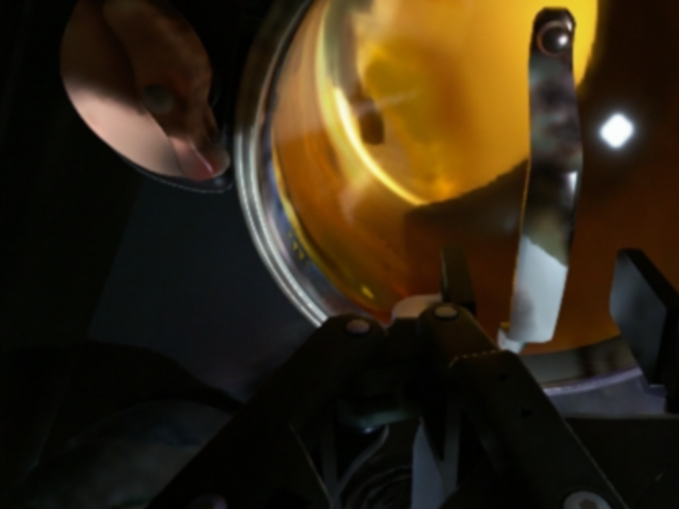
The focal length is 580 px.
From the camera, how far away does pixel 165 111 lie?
19.3cm

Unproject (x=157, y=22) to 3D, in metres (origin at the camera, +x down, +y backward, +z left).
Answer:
(-0.069, -0.178, 0.052)

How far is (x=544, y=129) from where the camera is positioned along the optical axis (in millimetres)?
155

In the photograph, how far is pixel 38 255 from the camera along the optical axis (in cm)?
44.3

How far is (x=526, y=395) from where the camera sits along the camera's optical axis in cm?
8.7

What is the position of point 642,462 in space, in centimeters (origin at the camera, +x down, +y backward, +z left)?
(3.1, -8.2, -4.6)

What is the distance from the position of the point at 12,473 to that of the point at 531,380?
625mm

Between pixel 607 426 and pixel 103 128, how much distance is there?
0.185m

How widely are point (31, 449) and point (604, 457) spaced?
60.0cm

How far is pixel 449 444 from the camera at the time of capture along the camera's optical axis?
0.347 ft

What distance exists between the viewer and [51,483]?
16.36 inches

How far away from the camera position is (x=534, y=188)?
0.157 meters

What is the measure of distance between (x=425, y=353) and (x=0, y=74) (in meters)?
0.174

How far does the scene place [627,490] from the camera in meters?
0.078

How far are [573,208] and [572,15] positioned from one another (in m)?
0.057

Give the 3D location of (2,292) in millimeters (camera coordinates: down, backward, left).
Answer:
(25, -455, 232)

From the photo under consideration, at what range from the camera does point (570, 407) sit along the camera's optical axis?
362 millimetres
